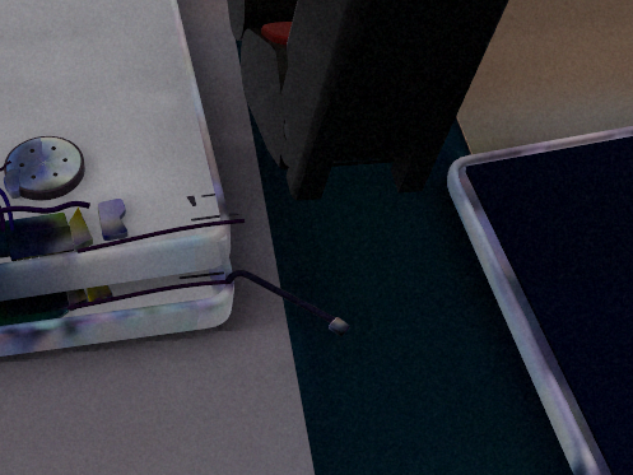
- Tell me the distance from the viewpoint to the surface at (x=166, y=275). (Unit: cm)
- Around 36.3 cm
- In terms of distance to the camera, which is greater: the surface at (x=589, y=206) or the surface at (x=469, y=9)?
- The surface at (x=589, y=206)
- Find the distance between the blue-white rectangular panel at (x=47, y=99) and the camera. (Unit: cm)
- Around 39.6 cm
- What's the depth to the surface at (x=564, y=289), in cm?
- Around 38.2 cm
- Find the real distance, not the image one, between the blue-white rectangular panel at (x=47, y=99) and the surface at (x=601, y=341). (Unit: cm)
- Around 20.2 cm
